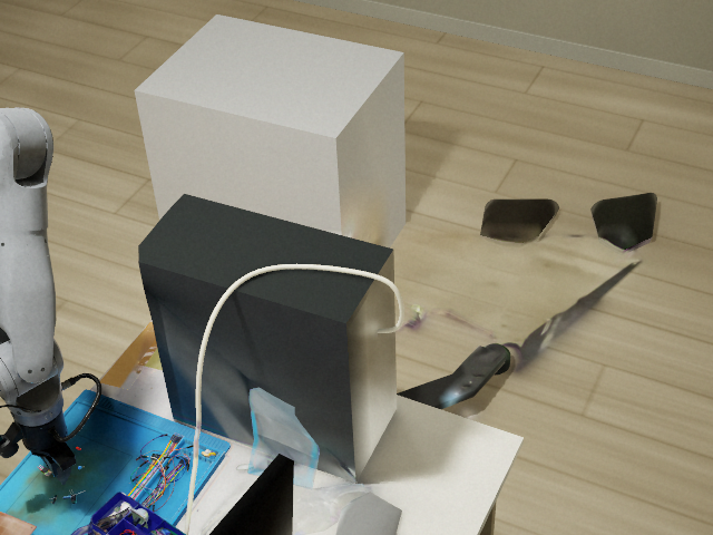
Question: Quick one: depth of the spot at pixel (148,249)? Reply in plain English.
Answer: 5.5 ft from the camera.

Question: How far are the spot at pixel (358,268) and the spot at pixel (140,496) from each other? Reply in plain English.
Answer: Roughly 1.7 ft in a straight line.

Question: What distance separates the rainbow ribbon cable at (174,440) from the camera? Reply in plain English.
Answer: Somewhere near 6.0 ft.

Question: what depth is the spot at pixel (226,380) at
Reply in plain English.
Answer: Roughly 5.7 ft.

Question: So how far away from us is the blue edged plastic bag at (269,422) in this picture? Reply in plain English.
Answer: About 5.7 ft from the camera.

